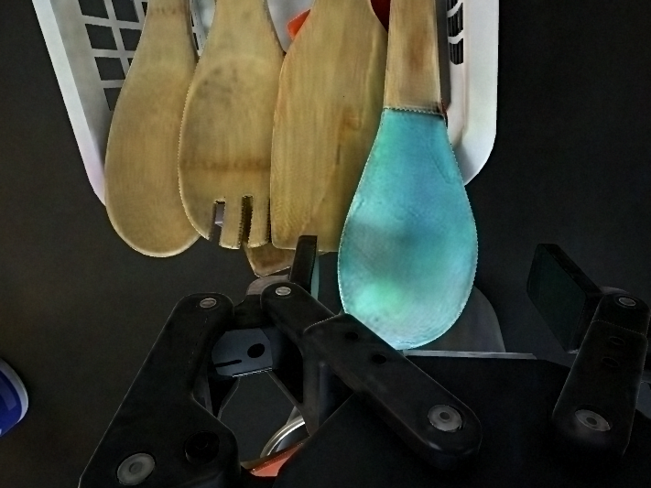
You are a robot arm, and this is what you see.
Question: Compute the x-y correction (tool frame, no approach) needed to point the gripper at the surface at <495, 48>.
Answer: 28 millimeters to the right, then 71 millimeters up.

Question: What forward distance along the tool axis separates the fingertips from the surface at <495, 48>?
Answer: 31 millimeters.

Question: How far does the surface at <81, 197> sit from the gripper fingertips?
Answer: 320 millimeters.

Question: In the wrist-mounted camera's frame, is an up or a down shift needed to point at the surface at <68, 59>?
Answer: Up.

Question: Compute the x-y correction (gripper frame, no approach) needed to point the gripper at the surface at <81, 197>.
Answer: 250 millimeters to the left, then 45 millimeters down.

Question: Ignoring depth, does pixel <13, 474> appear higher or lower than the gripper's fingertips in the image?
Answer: Lower.

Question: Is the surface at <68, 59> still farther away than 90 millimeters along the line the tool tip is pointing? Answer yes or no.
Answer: No.

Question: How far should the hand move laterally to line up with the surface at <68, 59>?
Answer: 154 millimeters to the left.

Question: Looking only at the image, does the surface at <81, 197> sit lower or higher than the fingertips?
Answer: Higher.

